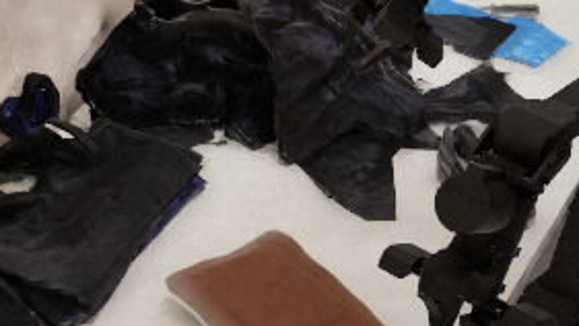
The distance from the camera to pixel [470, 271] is one hundred thirty-nine centimetres.
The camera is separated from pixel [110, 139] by two hundred six centimetres.
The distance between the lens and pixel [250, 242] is one hundred ninety-one centimetres.
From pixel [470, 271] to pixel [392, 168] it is seventy-three centimetres.
